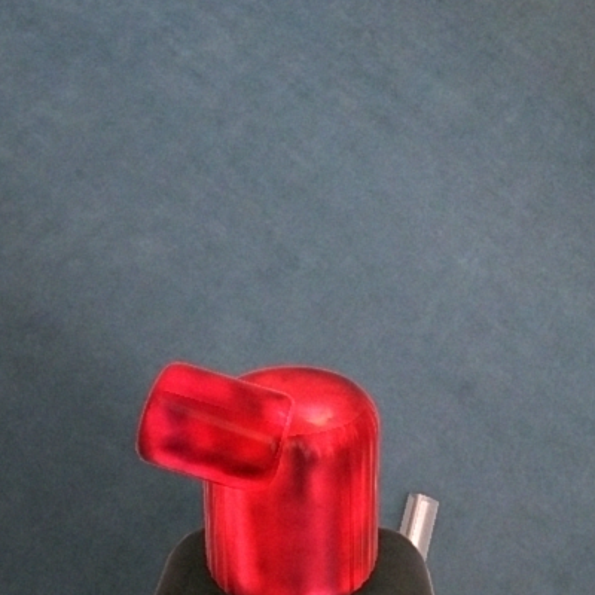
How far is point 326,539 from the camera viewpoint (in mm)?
85

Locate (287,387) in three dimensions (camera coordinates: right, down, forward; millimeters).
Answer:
(-1, 13, 92)

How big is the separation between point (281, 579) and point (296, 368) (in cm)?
3.1

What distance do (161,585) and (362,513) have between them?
0.039m

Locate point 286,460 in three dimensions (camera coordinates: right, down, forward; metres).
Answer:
(-0.001, 0.021, 0.081)

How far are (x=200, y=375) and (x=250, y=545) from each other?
0.97 inches

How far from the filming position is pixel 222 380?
0.280 ft

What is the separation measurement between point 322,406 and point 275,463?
0.010 meters

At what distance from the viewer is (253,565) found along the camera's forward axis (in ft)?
0.281

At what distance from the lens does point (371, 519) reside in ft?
0.299

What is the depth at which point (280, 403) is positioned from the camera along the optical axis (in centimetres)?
8.4

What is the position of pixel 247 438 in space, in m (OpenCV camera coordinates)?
(-0.006, 0.018, 0.080)

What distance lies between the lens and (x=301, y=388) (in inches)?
3.60

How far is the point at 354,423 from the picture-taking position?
0.280 feet

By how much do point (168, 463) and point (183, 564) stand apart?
1.20 inches

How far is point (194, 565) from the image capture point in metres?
0.101

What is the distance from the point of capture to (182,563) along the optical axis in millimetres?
104
